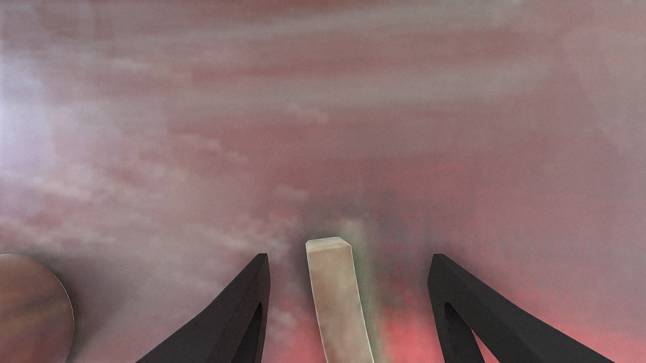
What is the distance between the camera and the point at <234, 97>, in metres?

About 0.122 metres

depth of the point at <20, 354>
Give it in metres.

About 0.108 metres

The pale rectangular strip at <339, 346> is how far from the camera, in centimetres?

About 10.1 centimetres

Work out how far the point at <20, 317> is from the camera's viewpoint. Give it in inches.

About 4.4 inches

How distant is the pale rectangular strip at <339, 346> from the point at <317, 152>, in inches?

About 2.6 inches

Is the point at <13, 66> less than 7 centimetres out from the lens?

No

